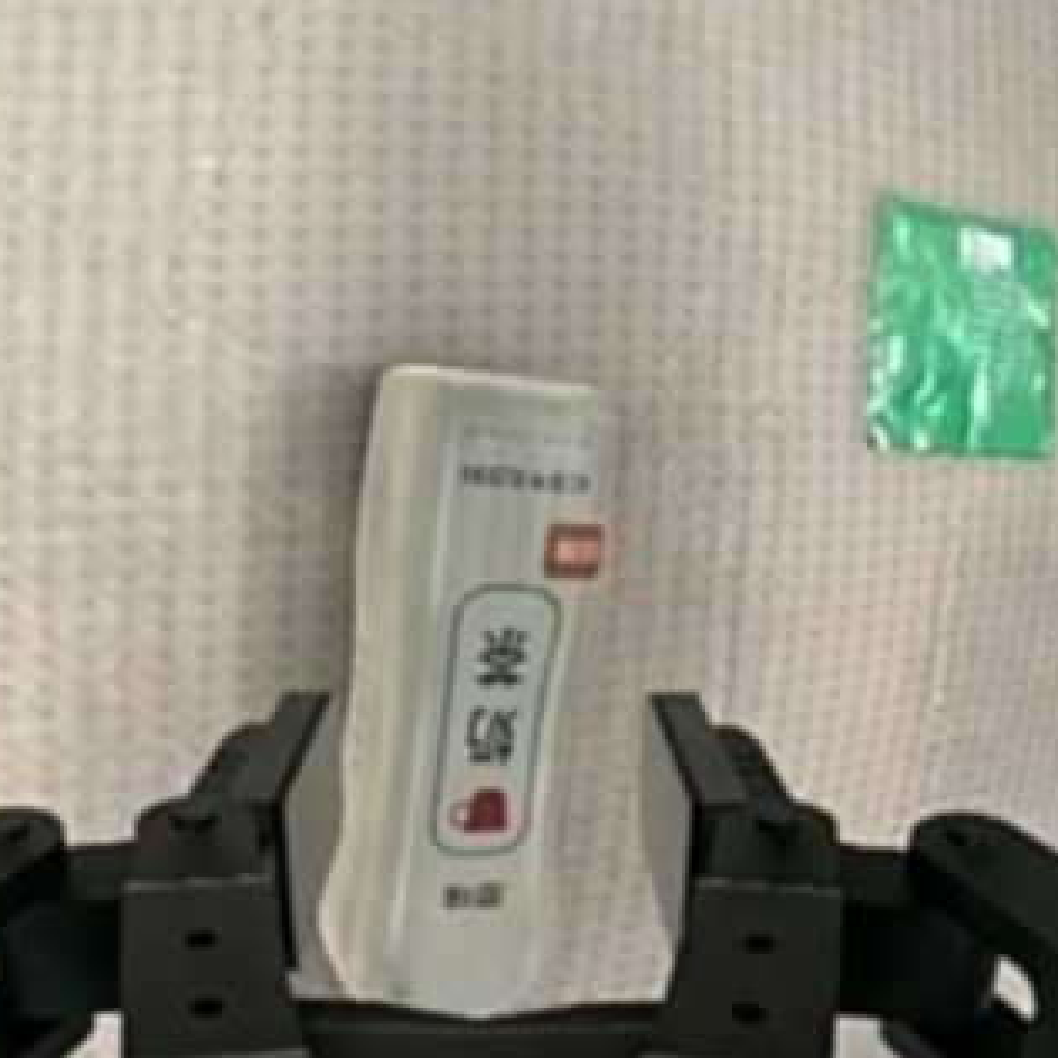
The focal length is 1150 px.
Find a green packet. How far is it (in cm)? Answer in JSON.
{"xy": [972, 327], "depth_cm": 38.7}
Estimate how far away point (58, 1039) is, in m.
0.10
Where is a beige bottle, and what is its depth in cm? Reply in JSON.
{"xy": [404, 878], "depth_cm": 27.2}
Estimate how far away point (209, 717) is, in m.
0.31
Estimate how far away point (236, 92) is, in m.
0.30
